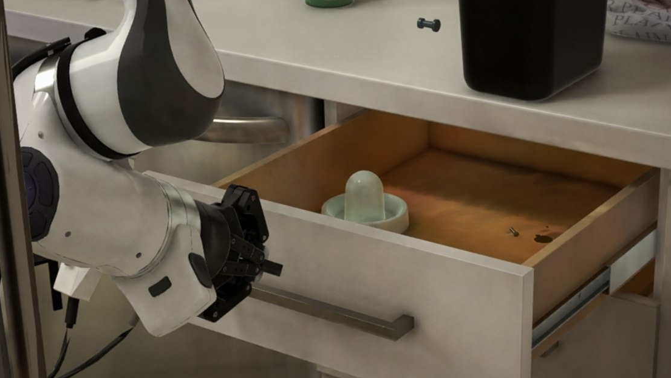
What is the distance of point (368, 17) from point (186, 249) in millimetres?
785

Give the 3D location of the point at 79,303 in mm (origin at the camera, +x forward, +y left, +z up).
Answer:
(2174, 373, -167)

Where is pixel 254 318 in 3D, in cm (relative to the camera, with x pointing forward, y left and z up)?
(152.4, 8.3, -13.2)

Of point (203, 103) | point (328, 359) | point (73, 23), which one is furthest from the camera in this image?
point (73, 23)

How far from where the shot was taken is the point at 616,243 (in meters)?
1.56

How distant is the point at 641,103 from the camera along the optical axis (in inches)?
62.96

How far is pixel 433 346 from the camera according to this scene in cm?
139.7

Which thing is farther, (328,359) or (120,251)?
(328,359)

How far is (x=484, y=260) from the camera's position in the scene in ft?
4.41

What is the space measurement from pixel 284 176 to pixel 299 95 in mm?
131

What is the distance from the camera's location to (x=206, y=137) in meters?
1.83

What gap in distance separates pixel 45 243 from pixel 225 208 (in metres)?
0.23

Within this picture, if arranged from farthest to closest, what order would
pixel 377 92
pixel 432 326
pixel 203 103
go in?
1. pixel 377 92
2. pixel 432 326
3. pixel 203 103

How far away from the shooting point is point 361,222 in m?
1.71

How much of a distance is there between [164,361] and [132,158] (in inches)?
33.12

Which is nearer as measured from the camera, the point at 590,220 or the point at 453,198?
the point at 590,220

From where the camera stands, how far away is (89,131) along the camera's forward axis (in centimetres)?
115.8

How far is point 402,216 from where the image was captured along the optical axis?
5.579ft

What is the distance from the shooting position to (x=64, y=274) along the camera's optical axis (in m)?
1.31

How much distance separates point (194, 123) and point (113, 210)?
9.2 centimetres

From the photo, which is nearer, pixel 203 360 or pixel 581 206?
pixel 581 206

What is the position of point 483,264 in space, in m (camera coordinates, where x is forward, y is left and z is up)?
(1.335, -0.132, -0.067)

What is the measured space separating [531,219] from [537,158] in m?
0.16
